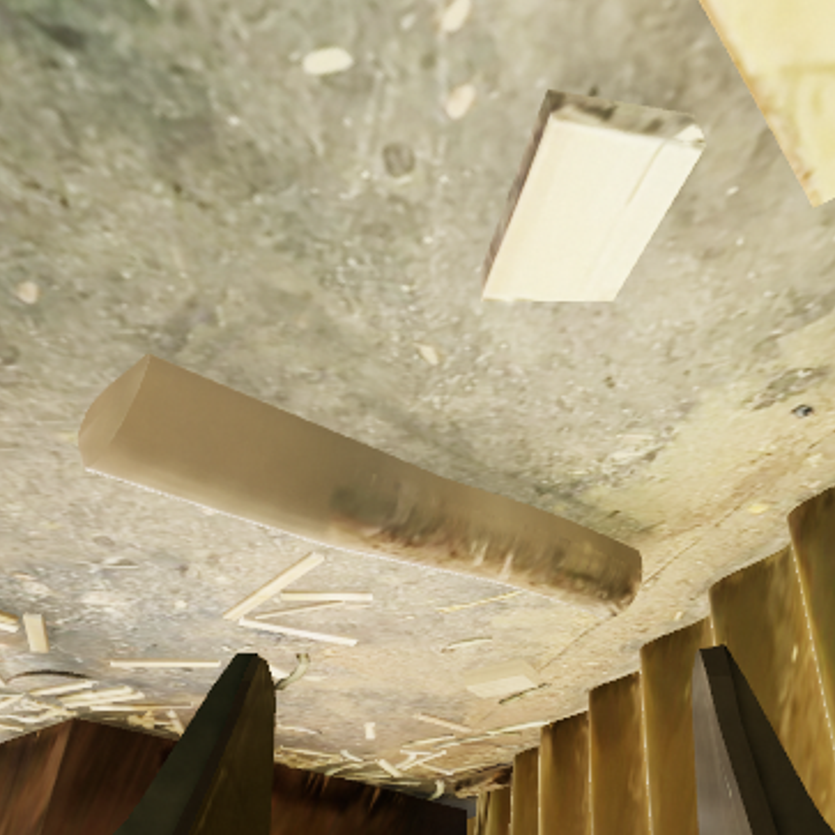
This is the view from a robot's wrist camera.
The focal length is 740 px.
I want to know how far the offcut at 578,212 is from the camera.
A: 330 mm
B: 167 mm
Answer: B
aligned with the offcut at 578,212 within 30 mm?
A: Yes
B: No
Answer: B
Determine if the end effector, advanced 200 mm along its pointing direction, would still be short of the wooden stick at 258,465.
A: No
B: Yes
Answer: A
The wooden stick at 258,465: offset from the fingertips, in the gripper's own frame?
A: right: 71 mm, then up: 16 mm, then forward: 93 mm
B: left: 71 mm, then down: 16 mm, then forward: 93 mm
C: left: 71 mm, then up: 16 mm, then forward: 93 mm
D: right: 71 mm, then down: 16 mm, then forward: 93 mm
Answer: B
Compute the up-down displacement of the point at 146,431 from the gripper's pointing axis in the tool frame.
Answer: Up: 2 mm
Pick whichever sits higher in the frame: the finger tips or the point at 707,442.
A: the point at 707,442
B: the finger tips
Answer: A
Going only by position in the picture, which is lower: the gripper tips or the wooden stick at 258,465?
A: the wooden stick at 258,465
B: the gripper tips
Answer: B
